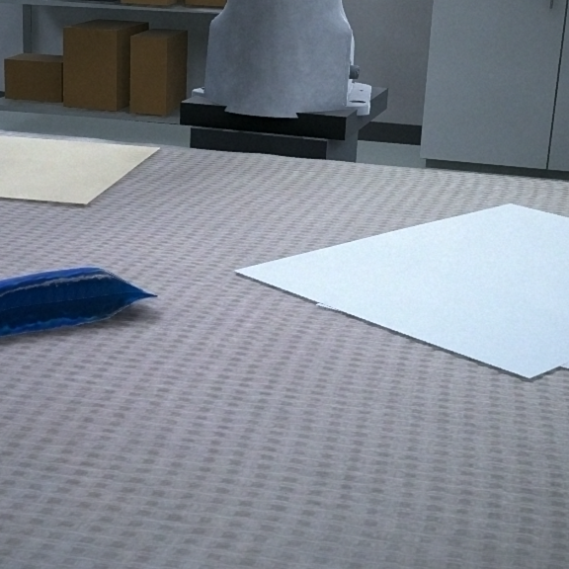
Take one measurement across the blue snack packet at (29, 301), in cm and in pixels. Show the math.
True size ~ 3.0 cm
Opposite edges: (25, 275), (34, 330)
Size in the image = sqrt((34 - 25)**2 + (330 - 275)**2) = 56 px
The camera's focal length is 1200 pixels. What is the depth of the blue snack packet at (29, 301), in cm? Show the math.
Distance = focal length * true size / size in the image = 1200 * 3.0 / 56 = 64.3 cm
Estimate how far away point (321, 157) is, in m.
1.160
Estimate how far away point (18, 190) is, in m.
0.913
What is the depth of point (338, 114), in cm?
116.5
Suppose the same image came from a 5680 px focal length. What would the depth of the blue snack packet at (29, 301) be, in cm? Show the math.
Distance = focal length * true size / size in the image = 5680 * 3.0 / 56 = 304.3 cm
